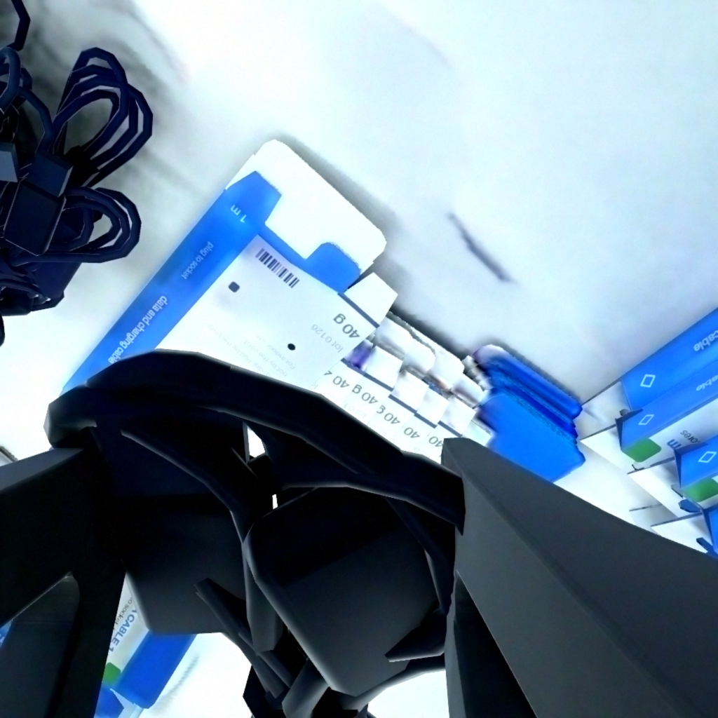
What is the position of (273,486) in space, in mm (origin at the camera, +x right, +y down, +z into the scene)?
(-8, 11, 72)

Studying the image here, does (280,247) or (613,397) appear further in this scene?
(613,397)

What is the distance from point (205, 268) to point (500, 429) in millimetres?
152

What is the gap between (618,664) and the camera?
3.2 centimetres

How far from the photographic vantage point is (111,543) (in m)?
0.080

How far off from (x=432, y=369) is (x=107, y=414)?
299 mm

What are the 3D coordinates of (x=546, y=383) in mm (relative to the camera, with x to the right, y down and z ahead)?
(84, 11, 363)

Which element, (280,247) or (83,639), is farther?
(280,247)

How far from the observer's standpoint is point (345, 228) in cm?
31.5

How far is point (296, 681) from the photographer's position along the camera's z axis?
91 millimetres

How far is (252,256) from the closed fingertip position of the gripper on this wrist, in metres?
0.257

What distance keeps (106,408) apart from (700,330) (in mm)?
312

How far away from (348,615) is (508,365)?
29.4cm

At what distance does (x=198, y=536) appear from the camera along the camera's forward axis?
0.078 metres

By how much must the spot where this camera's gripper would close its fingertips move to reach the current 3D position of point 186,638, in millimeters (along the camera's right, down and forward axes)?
(-102, 165, 436)

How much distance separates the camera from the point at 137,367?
67 mm

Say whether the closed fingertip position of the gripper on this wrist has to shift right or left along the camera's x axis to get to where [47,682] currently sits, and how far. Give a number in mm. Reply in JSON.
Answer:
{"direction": "left", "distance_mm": 18}

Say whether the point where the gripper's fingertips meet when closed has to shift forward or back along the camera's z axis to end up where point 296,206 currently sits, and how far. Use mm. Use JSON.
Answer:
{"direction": "forward", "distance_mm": 231}

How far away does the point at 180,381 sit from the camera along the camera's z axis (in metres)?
0.066

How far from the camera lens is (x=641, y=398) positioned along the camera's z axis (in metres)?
0.345

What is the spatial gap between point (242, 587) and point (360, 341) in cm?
25.9

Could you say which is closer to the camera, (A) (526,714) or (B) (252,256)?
(A) (526,714)

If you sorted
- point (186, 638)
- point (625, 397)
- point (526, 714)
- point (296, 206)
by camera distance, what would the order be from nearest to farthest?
point (526, 714) → point (296, 206) → point (625, 397) → point (186, 638)

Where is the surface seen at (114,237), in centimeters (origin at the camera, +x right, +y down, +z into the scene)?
(-9.5, -4.7, 31.6)

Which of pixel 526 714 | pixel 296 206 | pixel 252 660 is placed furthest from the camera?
pixel 296 206

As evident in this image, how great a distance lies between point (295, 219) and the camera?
0.319 m
